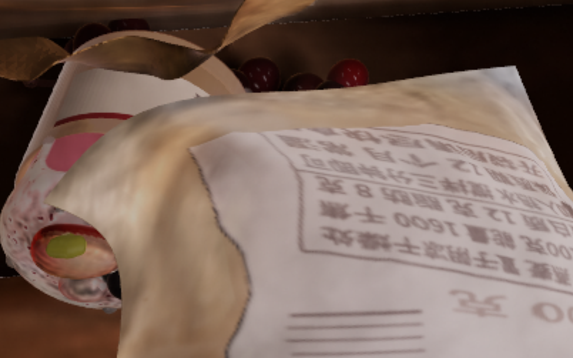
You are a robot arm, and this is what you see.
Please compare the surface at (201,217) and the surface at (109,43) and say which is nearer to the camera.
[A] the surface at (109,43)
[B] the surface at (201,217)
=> B
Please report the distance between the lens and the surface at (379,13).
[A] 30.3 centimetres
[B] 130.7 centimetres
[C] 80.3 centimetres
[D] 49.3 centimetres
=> D
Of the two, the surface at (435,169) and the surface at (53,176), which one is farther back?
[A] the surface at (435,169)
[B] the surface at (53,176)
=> B
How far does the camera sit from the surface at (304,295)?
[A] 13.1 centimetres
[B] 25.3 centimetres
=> A
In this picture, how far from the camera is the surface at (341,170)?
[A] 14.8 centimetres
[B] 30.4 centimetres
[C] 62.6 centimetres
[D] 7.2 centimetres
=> A
